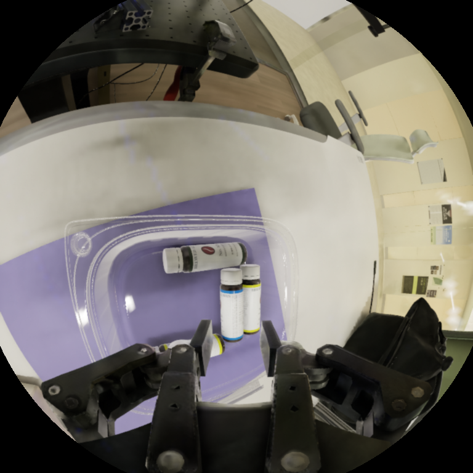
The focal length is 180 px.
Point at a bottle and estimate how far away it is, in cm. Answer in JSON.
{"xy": [227, 301], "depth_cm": 16.5}
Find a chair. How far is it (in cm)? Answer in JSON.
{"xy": [388, 148], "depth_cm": 81.8}
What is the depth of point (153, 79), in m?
0.750
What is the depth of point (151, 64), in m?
0.724
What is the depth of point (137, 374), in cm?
6.2
